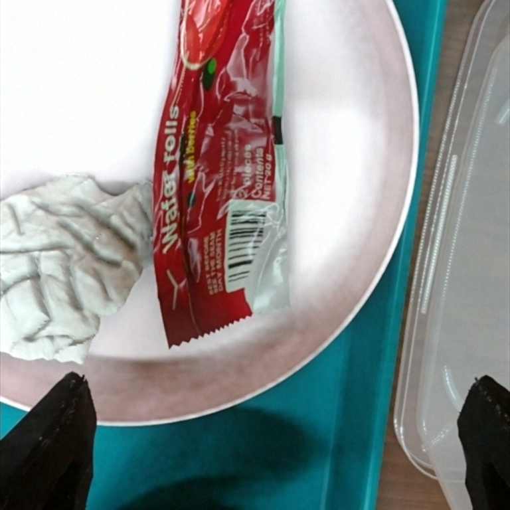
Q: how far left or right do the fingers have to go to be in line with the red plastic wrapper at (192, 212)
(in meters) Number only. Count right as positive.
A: -0.025
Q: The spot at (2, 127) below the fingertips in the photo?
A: no
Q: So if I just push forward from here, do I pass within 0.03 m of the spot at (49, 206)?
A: no
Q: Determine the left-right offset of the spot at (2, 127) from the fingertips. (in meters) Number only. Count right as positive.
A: -0.088
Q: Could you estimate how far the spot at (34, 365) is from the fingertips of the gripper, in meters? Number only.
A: 0.127
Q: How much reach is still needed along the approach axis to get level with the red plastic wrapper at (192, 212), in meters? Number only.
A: 0.089
